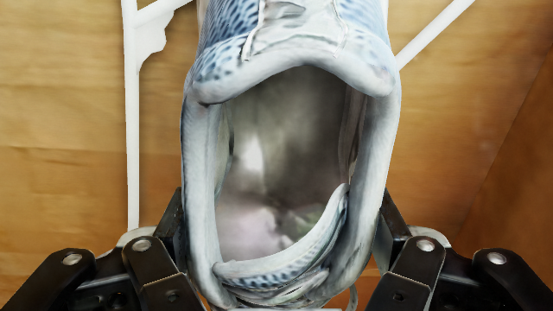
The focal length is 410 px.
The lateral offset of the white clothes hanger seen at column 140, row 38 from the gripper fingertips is 7cm to the left.
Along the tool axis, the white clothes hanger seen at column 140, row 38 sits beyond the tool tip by 7cm.
